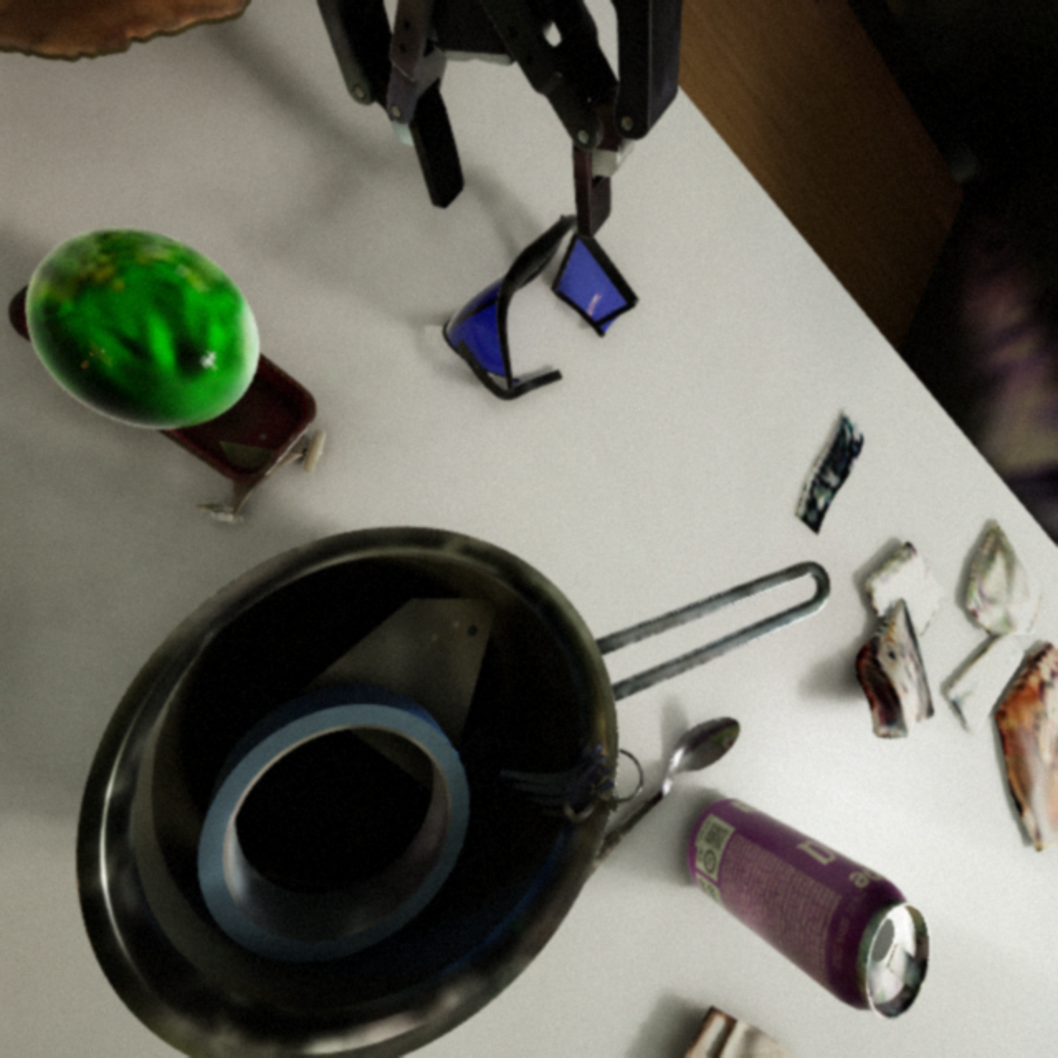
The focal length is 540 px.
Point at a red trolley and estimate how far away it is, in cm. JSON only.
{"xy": [283, 409], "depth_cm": 24.0}
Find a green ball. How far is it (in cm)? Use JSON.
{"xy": [103, 308], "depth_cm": 15.9}
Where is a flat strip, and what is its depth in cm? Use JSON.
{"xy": [829, 467], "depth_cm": 44.4}
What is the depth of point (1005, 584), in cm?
54.9
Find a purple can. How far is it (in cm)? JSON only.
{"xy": [792, 911], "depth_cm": 29.0}
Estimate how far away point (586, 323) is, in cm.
34.4
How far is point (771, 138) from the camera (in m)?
1.524
